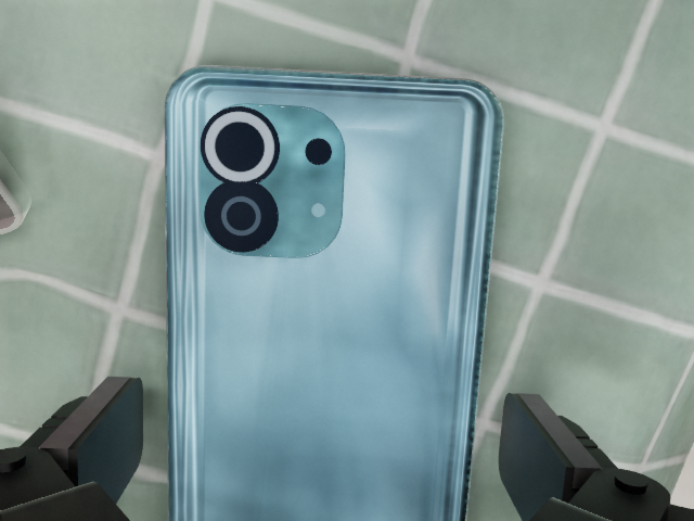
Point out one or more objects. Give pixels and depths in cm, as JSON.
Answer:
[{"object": "blue phone", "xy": [284, 325], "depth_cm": 14.1}]

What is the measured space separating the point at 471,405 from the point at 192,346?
6.8 centimetres

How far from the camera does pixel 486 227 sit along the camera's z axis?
13.9cm

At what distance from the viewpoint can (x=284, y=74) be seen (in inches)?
5.17

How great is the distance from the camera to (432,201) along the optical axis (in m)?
0.136

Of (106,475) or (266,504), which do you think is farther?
(266,504)

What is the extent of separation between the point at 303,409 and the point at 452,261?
5.0 centimetres

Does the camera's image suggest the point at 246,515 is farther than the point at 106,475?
Yes

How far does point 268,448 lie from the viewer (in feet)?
0.482

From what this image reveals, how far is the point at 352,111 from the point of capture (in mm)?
132

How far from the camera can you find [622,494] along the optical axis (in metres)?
0.098

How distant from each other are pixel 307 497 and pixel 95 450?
0.056m

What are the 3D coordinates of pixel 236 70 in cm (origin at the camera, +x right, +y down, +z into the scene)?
(-2.4, -4.1, 13.2)

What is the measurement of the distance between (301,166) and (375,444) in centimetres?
6.9

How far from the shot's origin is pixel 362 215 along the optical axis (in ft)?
0.448

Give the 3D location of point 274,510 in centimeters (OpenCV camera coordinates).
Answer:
(-1.8, 6.2, 15.0)

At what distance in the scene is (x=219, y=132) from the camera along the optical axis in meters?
0.131
